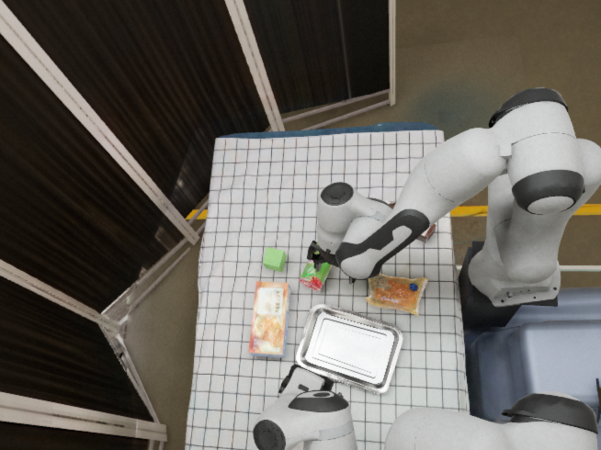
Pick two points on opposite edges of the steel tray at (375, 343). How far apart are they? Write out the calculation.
Real size ≈ 25.6 cm
Opposite edges: (303, 333), (396, 362)
Size in pixels = √((396 - 303)² + (362 - 333)²) = 97 px
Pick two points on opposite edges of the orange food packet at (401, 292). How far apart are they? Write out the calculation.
Real size ≈ 13.8 cm
Opposite edges: (369, 285), (420, 296)
Size in pixels = √((420 - 369)² + (296 - 285)²) = 52 px
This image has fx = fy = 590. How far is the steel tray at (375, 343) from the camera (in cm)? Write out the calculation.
Depth = focal length · real size / size in pixels = 590 · 25.6 / 97 = 155.7 cm
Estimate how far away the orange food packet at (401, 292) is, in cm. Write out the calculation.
Depth = focal length · real size / size in pixels = 590 · 13.8 / 52 = 156.6 cm
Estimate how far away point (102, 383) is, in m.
2.033
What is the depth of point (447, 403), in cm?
149.1
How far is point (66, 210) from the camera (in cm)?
188.0
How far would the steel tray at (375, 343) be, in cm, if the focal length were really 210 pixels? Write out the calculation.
Depth = focal length · real size / size in pixels = 210 · 25.6 / 97 = 55.4 cm
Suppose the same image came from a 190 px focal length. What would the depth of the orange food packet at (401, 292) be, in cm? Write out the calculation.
Depth = focal length · real size / size in pixels = 190 · 13.8 / 52 = 50.4 cm
